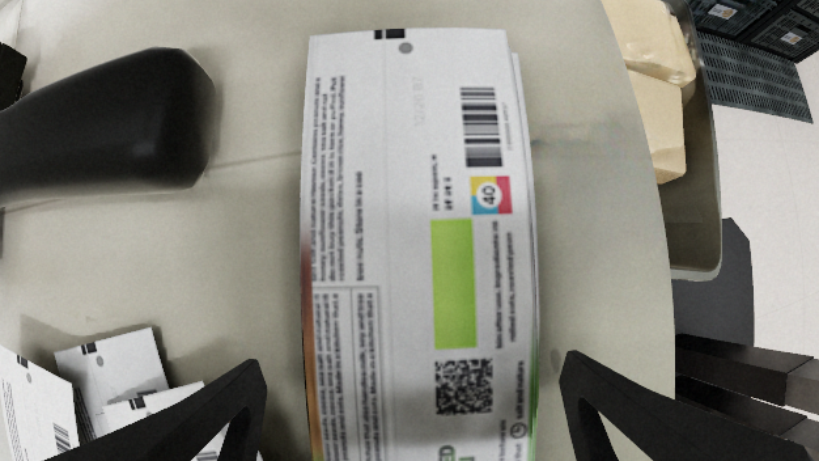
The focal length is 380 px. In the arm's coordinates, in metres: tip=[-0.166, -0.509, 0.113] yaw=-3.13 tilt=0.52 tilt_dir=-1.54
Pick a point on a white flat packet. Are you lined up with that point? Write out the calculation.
White flat packet: at (394, 198)
Going straight down, the gripper lands at: (413, 365)
Gap right in the picture ≈ -0.005 m
Gap up in the picture ≈ 0.056 m
Picture right, in the arm's axes = (cos(yaw), sin(yaw)) = (cos(-3.13), sin(-3.13)) = (-1.000, -0.012)
Picture up, in the arm's axes = (-sin(yaw), cos(yaw)) = (0.012, -1.000)
Move = gap right × picture right + gap up × picture up = -0.005 × (-1.000, -0.012) + 0.056 × (0.012, -1.000) = (0.006, -0.056) m
New position = tip + move = (-0.166, -0.509) + (0.006, -0.056) = (-0.160, -0.565) m
Distance to move = √(0.006² + (-0.056)²) = 0.056 m
Lined up (within 0.02 m)? 0.056 ≥ 0.02, so no
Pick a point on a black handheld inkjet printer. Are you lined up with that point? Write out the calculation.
Black handheld inkjet printer: at (160, 147)
Going straight down, the gripper lands at: (413, 365)
Gap right in the picture ≈ -0.083 m
Gap up in the picture ≈ 0.073 m
Picture right, in the arm's axes = (cos(yaw), sin(yaw)) = (cos(-3.13), sin(-3.13)) = (-1.000, -0.012)
Picture up, in the arm's axes = (-sin(yaw), cos(yaw)) = (0.012, -1.000)
Move = gap right × picture right + gap up × picture up = -0.083 × (-1.000, -0.012) + 0.073 × (0.012, -1.000) = (0.084, -0.072) m
New position = tip + move = (-0.166, -0.509) + (0.084, -0.072) = (-0.082, -0.581) m
Distance to move = √(0.084² + (-0.072)²) = 0.111 m
Lined up (within 0.02 m)? 0.111 ≥ 0.02, so no
